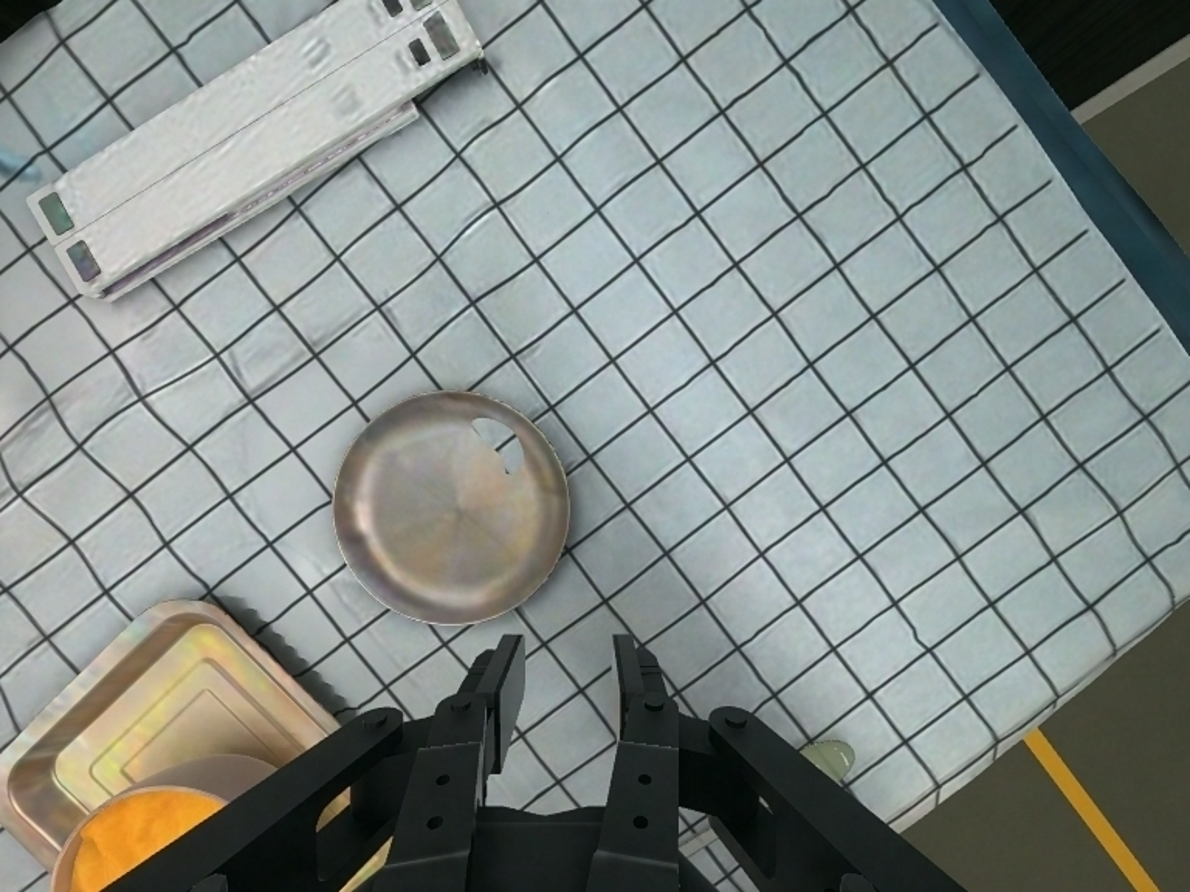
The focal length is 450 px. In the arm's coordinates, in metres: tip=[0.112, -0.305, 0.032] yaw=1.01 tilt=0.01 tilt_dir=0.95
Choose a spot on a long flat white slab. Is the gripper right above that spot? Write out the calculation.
Long flat white slab: at (261, 135)
Going straight down, the gripper lands at: (578, 557)
Error right in the image ≈ -0.174 m
Error up in the image ≈ 0.239 m
Image right, in the arm's axes = (cos(yaw), sin(yaw)) = (cos(1.01), sin(1.01)) = (0.532, 0.847)
Image up, in the arm's axes = (-sin(yaw), cos(yaw)) = (-0.847, 0.532)
Move = error right × image right + error up × image up = -0.174 × (0.532, 0.847) + 0.239 × (-0.847, 0.532) = (-0.295, -0.020) m
Target = tip + move = (0.112, -0.305) + (-0.295, -0.020) = (-0.183, -0.325) m
Distance to move = √((-0.295)² + (-0.020)²) = 0.296 m
Lined up (within 0.02 m)? 0.296 ≥ 0.02, so no
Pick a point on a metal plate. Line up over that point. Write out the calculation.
Metal plate: at (429, 555)
Going straight down, the gripper lands at: (578, 557)
Error right in the image ≈ -0.090 m
Error up in the image ≈ 0.002 m
Image right, in the arm's axes = (cos(yaw), sin(yaw)) = (cos(1.01), sin(1.01)) = (0.532, 0.847)
Image up, in the arm's axes = (-sin(yaw), cos(yaw)) = (-0.847, 0.532)
Move = error right × image right + error up × image up = -0.090 × (0.532, 0.847) + 0.002 × (-0.847, 0.532) = (-0.050, -0.075) m
Target = tip + move = (0.112, -0.305) + (-0.050, -0.075) = (0.062, -0.380) m
Distance to move = √((-0.050)² + (-0.075)²) = 0.090 m
Lined up to begin with (within 0.02 m)? 0.090 ≥ 0.02, so no
